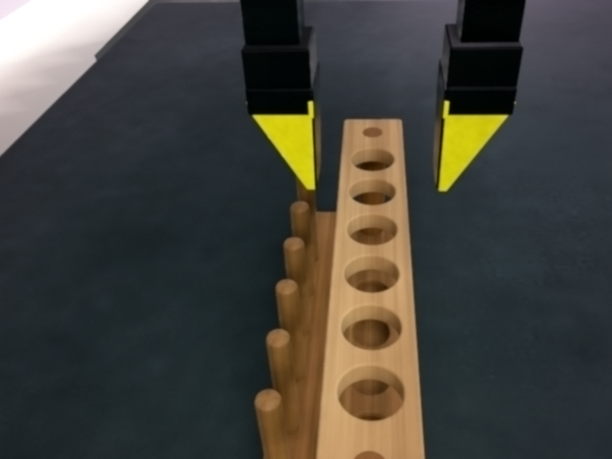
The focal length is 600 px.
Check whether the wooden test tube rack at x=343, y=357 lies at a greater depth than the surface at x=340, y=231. nope
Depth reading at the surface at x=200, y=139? about 52.2 cm
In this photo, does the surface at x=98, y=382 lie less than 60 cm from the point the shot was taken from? yep
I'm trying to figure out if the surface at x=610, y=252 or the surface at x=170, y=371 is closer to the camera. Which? the surface at x=170, y=371
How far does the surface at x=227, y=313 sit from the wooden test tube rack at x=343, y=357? about 15.1 cm
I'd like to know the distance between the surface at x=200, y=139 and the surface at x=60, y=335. about 22.5 cm
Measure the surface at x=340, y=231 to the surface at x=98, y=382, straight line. about 15.8 cm
